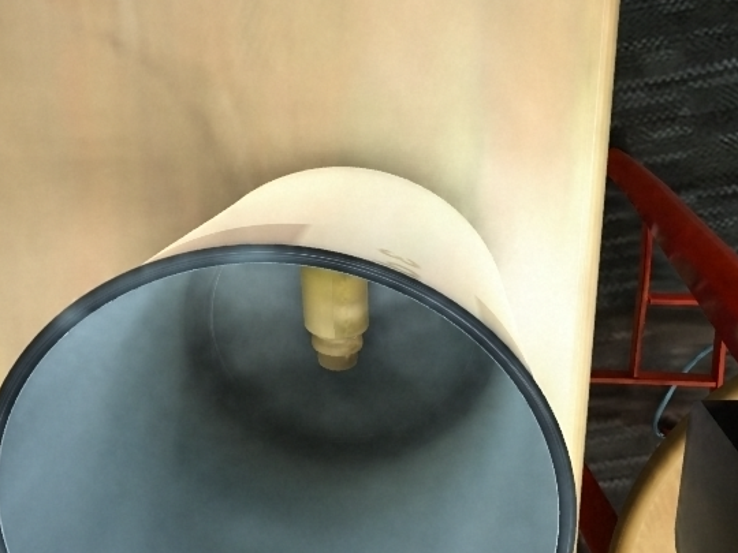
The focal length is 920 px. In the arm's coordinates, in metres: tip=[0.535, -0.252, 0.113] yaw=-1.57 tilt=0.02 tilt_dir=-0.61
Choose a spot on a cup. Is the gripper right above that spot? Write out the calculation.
Cup: at (265, 470)
Spot straight below the gripper: (358, 281)
Gap right in the image ≈ -0.020 m
Gap up in the image ≈ -0.040 m
Image right, in the arm's axes = (cos(yaw), sin(yaw)) = (cos(-1.57), sin(-1.57)) = (0.001, -1.000)
Image up, in the arm's axes = (-sin(yaw), cos(yaw)) = (1.000, 0.001)
Move = gap right · image right + gap up · image up = -0.020 · (0.001, -1.000) + (-0.040) · (1.000, 0.001) = (-0.040, 0.020) m
Target = tip + move = (0.535, -0.252) + (-0.040, 0.020) = (0.495, -0.232) m
Length of the move = √((-0.040)² + 0.020²) = 0.045 m
Lined up (within 0.02 m)? 0.045 ≥ 0.02, so no
